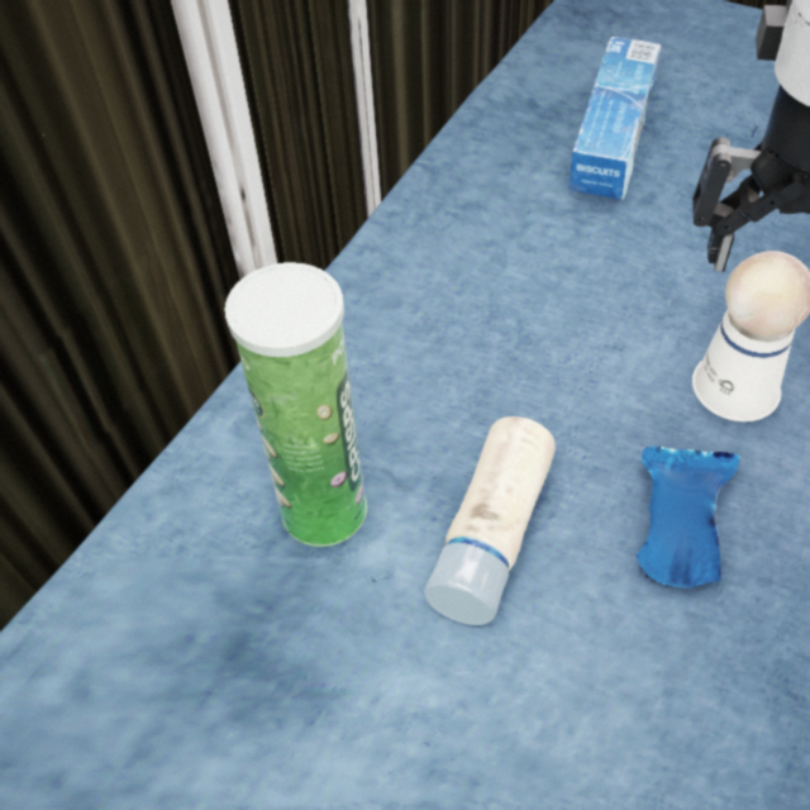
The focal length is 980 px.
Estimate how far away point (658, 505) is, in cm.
74.3
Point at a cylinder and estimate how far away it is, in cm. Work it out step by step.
Location: (494, 509)
Edge pixels: (473, 476), (535, 501)
Apparent span = √((535 - 473)² + (501 - 476)²) = 67 px
True span ≈ 5.0 cm
Distance from the camera = focal length · true span / apparent span = 980 · 5.0 / 67 = 73.1 cm
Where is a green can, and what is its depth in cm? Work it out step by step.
Location: (319, 398)
Edge pixels: (263, 447), (355, 431)
Apparent span = √((355 - 263)² + (447 - 431)²) = 93 px
True span ≈ 6.4 cm
Distance from the camera = focal length · true span / apparent span = 980 · 6.4 / 93 = 67.4 cm
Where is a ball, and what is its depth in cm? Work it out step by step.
Location: (773, 298)
Edge pixels: (767, 252), (767, 336)
Apparent span = 336 - 252 = 84 px
True span ≈ 6.3 cm
Distance from the camera = focal length · true span / apparent span = 980 · 6.3 / 84 = 73.5 cm
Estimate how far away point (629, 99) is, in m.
1.012
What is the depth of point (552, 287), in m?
0.920
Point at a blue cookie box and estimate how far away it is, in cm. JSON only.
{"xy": [625, 61], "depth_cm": 105.4}
